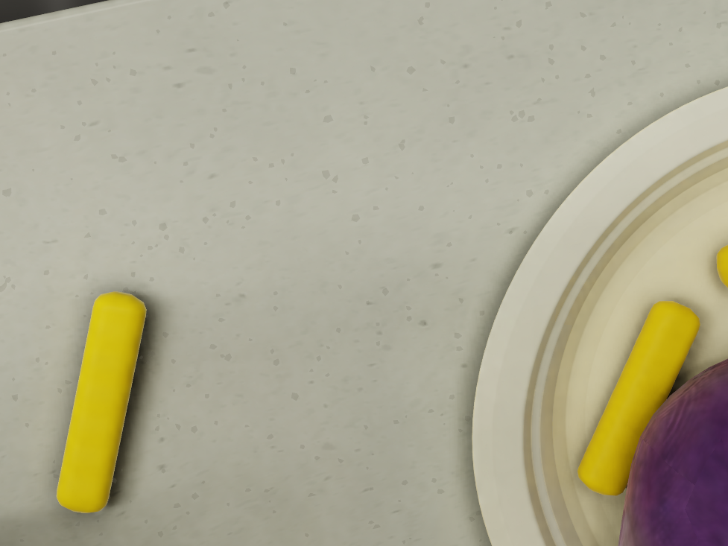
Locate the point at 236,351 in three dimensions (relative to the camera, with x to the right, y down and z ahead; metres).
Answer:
(-0.031, 0.020, 0.284)

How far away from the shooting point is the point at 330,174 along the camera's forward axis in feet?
0.916

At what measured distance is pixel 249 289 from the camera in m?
0.282

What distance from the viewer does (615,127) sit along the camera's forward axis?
286 mm

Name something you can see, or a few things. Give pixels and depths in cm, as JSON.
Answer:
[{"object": "yellow toy chip", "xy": [104, 401], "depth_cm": 27.1}]

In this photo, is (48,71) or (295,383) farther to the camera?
(295,383)

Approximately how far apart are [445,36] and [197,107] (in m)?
0.062

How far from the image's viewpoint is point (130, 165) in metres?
0.273

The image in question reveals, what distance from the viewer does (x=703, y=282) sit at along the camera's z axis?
294 mm

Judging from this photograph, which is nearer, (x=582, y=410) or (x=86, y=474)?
(x=86, y=474)

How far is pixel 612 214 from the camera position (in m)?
0.276

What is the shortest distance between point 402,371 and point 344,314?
21 millimetres

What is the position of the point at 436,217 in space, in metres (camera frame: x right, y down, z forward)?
(0.018, -0.014, 0.284)

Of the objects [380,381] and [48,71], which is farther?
[380,381]

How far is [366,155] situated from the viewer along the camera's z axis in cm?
28.0

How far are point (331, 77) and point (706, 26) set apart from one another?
0.094 meters

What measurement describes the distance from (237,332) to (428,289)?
0.160 ft

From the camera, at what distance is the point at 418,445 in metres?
0.294
